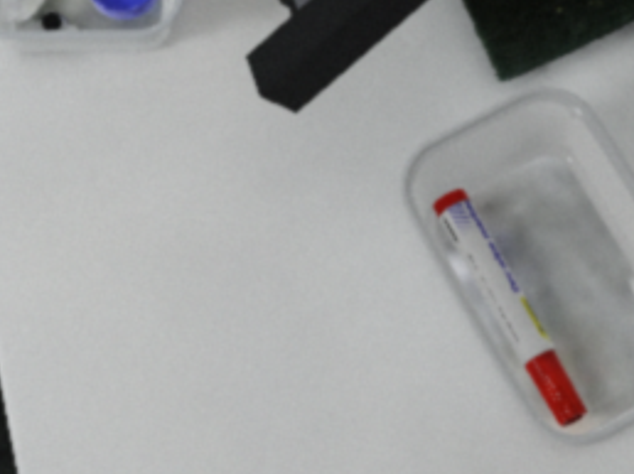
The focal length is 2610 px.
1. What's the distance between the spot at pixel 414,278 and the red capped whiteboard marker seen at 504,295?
about 5 centimeters
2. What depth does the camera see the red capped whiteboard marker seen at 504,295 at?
about 131 centimeters
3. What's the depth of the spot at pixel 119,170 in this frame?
about 137 centimeters
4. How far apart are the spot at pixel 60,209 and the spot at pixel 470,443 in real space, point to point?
about 25 centimeters
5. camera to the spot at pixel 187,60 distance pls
about 139 centimeters
